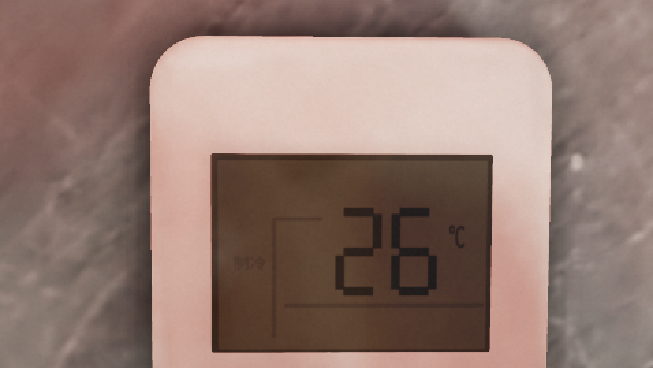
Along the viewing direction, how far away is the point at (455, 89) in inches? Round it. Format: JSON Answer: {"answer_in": 3}
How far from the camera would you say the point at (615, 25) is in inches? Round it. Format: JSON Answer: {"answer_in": 4}
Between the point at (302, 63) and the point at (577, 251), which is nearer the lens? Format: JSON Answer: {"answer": "point at (302, 63)"}
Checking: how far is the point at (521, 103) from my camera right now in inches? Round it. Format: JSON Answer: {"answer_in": 3}
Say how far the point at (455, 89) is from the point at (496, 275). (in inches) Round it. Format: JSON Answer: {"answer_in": 1}
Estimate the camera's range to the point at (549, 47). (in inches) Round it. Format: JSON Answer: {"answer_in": 4}
